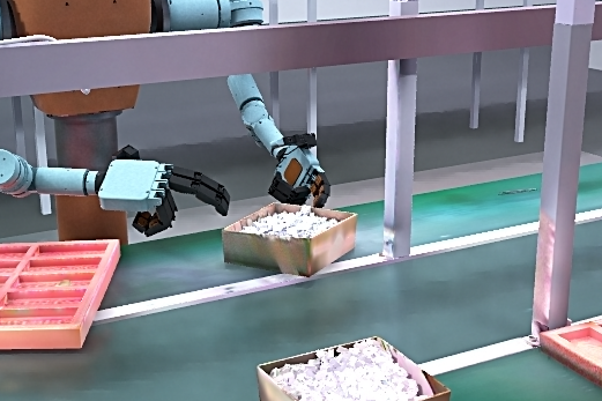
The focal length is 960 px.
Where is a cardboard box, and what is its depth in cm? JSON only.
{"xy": [318, 250], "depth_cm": 189.0}
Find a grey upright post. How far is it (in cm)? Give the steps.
Pixel: (556, 173)
Edges: (547, 326), (573, 25)
Apparent size = sqrt((573 - 547)^2 + (326 - 25)^2) = 302 px
True size: about 48.9 cm
Distance = focal length * true size / apparent size = 960 * 48.9 / 302 = 155.4 cm
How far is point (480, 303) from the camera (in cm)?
177.3
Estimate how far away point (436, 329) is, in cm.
166.4
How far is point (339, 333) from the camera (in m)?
1.654
